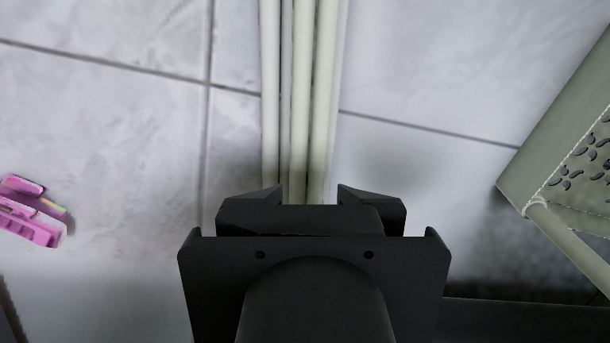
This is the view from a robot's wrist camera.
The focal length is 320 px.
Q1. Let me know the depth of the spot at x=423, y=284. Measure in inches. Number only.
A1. 4.8

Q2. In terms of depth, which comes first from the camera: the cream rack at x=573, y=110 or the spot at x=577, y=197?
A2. cream rack at x=573, y=110

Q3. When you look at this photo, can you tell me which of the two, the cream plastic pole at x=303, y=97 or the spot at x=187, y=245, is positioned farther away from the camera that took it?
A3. cream plastic pole at x=303, y=97

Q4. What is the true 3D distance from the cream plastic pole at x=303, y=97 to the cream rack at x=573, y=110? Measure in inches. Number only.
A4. 8.5

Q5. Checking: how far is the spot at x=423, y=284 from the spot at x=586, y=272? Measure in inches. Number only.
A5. 6.9

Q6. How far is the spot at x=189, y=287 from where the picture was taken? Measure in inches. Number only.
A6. 4.9

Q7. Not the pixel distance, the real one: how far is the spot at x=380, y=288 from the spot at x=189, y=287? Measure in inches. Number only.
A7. 2.9

